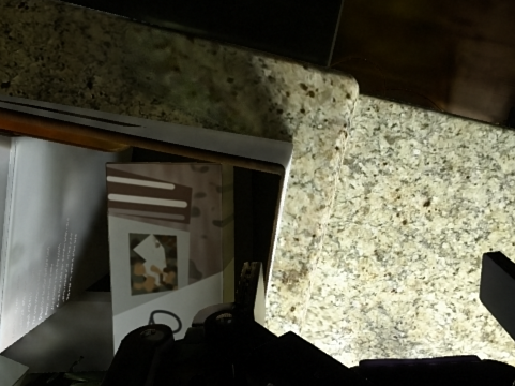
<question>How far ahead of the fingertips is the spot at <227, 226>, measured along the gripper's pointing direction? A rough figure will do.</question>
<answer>9 cm</answer>
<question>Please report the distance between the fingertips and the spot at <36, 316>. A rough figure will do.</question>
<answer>26 cm</answer>
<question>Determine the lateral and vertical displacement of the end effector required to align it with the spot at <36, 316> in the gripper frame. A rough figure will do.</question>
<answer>left 22 cm and down 8 cm</answer>
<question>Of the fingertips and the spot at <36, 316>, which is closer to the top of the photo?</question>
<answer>the fingertips</answer>
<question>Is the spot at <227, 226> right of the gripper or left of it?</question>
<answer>left</answer>
